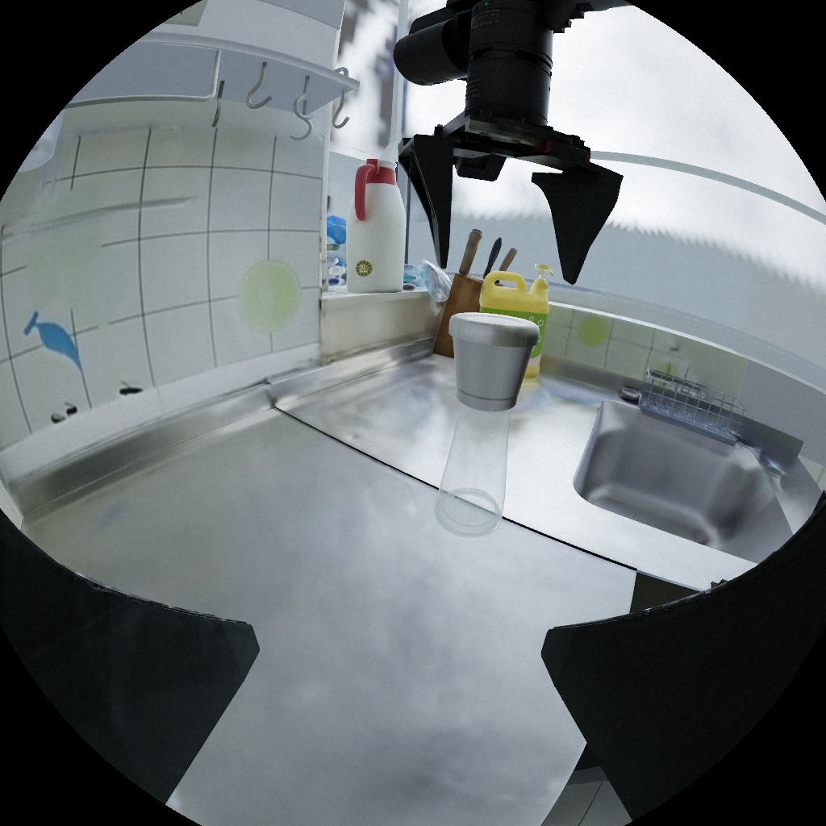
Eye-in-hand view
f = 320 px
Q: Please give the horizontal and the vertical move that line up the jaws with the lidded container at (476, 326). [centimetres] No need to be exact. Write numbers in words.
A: Four centimetres right, eleven centimetres up.
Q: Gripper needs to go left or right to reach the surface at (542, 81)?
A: Right.
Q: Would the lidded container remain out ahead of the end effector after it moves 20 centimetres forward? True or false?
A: False.
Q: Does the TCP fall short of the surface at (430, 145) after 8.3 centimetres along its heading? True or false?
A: False.
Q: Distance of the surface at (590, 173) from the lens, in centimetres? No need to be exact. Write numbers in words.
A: Fourteen centimetres.
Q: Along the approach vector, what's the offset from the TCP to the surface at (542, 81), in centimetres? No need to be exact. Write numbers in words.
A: Five centimetres.
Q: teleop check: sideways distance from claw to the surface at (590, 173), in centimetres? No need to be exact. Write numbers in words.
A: Twelve centimetres right.
